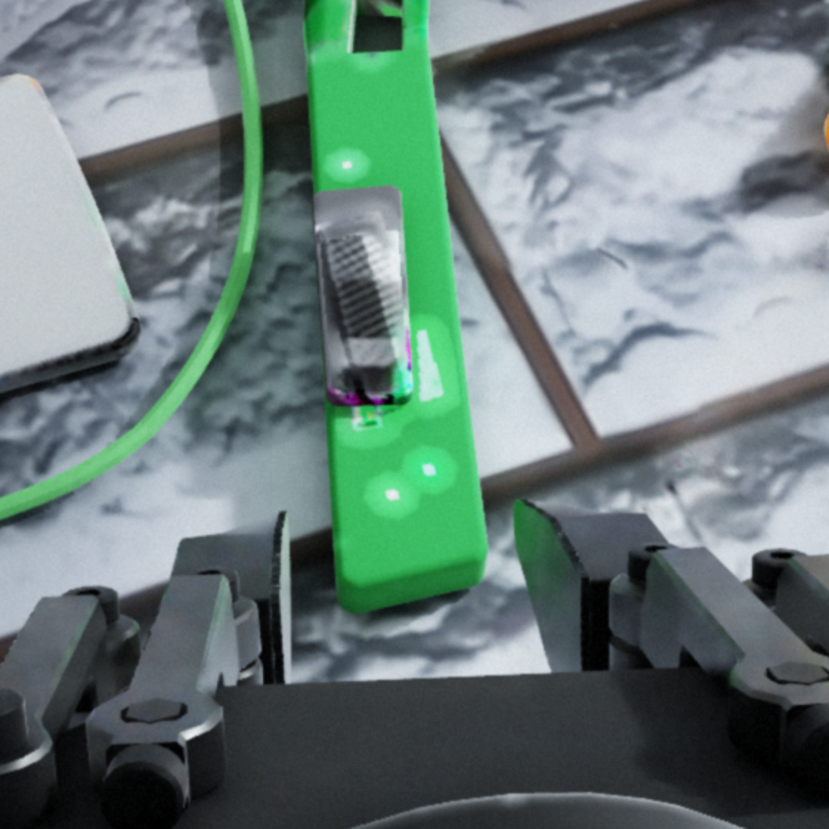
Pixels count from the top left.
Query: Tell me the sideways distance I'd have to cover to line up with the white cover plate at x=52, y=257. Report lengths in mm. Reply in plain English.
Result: Maybe 59 millimeters left.
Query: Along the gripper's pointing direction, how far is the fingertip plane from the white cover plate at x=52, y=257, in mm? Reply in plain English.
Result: Still 57 millimeters.
